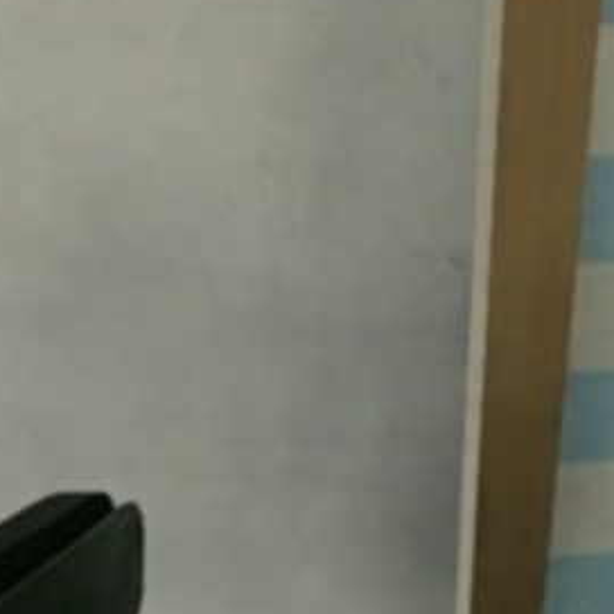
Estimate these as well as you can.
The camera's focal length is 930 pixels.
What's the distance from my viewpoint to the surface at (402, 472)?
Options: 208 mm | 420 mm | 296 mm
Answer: 296 mm
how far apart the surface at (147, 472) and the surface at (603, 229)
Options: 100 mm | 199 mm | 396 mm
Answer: 199 mm
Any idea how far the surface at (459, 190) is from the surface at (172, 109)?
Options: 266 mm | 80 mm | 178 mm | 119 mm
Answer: 80 mm
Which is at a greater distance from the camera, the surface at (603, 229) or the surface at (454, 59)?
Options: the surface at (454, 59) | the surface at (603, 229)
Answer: the surface at (454, 59)
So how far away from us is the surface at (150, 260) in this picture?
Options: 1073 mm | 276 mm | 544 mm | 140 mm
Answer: 276 mm
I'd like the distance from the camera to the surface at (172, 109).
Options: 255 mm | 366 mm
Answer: 255 mm
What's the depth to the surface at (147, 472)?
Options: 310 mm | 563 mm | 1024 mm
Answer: 310 mm
